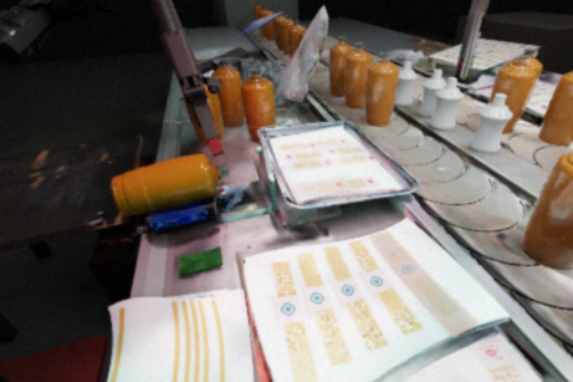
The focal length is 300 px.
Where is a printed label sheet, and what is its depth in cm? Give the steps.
Pixel: (326, 336)
Edge pixels: (258, 327), (418, 300)
Span in the image = sqrt((418 - 258)^2 + (327 - 300)^2) = 162 px
Physical span: about 21.7 cm
Depth = focal length * physical span / span in the image = 300 * 21.7 / 162 = 40.2 cm
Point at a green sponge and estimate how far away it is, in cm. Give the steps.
Pixel: (205, 260)
Edge pixels: (179, 266), (222, 256)
Span in the image = sqrt((222 - 179)^2 + (266 - 256)^2) = 44 px
Physical span: about 6.8 cm
Depth = focal length * physical span / span in the image = 300 * 6.8 / 44 = 46.4 cm
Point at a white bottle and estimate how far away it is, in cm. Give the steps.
Pixel: (489, 123)
Edge pixels: (480, 152), (502, 94)
Span in the image = sqrt((502 - 480)^2 + (152 - 94)^2) = 62 px
Physical span: about 13.5 cm
Depth = focal length * physical span / span in the image = 300 * 13.5 / 62 = 65.3 cm
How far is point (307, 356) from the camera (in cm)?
35.9
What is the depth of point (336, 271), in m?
0.47
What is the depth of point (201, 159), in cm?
54.4
